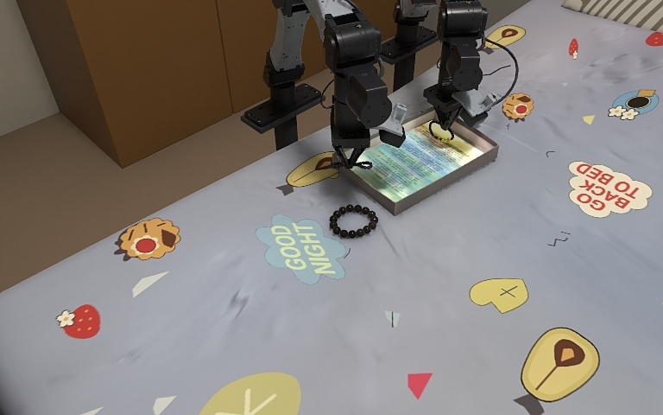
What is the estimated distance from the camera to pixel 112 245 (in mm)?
1043

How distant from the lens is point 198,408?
802 millimetres

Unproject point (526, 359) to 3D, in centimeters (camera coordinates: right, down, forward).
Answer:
(29.4, 22.9, 87.6)

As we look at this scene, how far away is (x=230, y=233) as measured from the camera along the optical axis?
41.94 inches

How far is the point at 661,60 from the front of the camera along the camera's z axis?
4.808 feet

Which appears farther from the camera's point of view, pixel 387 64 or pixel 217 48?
pixel 387 64

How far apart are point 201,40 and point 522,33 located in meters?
1.091

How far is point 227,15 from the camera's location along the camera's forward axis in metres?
2.079

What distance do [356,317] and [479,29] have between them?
59.3 cm

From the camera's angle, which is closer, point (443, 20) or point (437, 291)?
point (437, 291)

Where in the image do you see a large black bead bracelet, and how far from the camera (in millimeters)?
[343, 234], 1044 millimeters

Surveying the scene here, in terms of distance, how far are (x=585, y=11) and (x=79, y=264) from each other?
1.488 metres

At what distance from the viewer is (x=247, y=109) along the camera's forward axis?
2.366 m

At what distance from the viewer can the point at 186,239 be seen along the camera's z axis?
1.054m

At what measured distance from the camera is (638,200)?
1143 mm

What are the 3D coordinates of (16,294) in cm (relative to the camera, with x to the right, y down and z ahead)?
(-52.1, 14.4, 95.9)

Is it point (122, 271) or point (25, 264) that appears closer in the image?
point (122, 271)

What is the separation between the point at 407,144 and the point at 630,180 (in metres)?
0.461

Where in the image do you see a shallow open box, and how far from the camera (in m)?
(476, 136), 1.257 m
